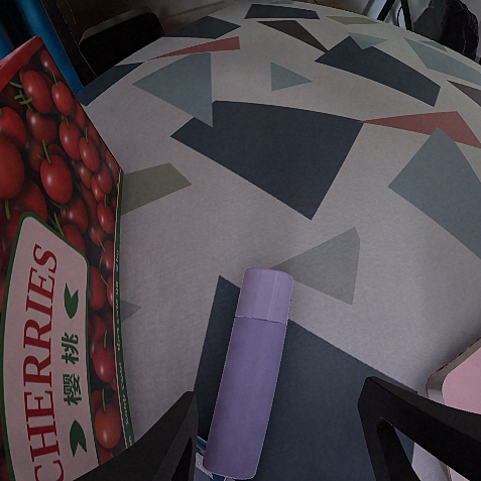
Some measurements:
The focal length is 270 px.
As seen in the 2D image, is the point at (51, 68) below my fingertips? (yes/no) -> no
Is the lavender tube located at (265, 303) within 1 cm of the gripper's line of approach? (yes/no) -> no
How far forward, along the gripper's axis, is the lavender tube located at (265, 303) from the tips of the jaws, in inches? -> 1 in
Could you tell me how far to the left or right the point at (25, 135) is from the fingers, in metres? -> 0.10 m left
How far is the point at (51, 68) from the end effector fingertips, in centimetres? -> 19 cm
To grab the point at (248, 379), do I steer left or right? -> left
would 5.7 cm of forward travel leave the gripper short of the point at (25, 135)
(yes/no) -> no
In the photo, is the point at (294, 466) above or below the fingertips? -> below
